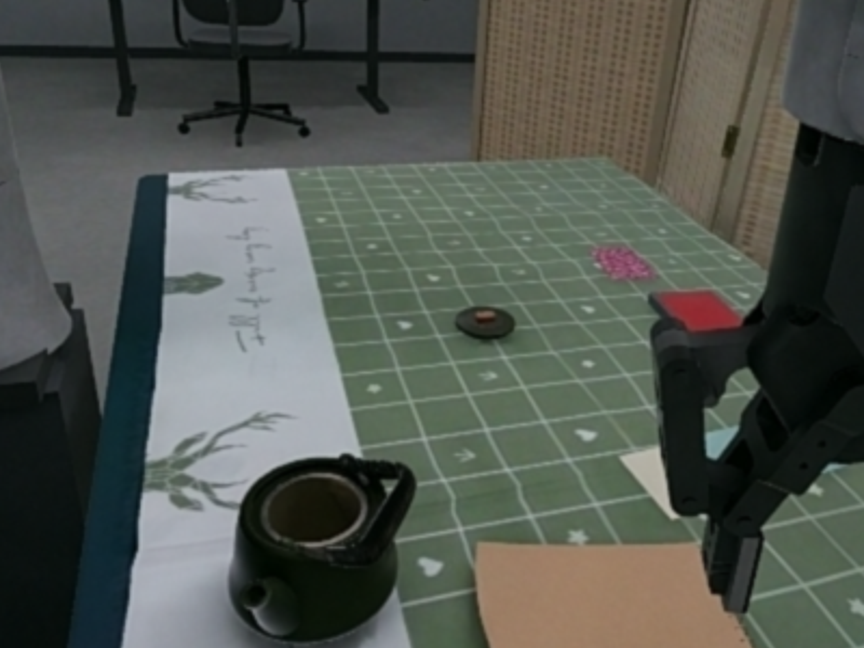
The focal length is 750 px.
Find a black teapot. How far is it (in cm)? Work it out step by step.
Position in the image: (290, 545)
Edge pixels: (302, 643), (334, 458)
Apparent span = sqrt((334 - 302)^2 + (643 - 458)^2) = 188 px
Physical span ≈ 9.6 cm
Depth = focal length * physical span / apparent span = 750 * 9.6 / 188 = 38.3 cm
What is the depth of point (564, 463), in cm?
54.8
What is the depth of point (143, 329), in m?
0.673
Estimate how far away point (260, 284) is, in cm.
77.0
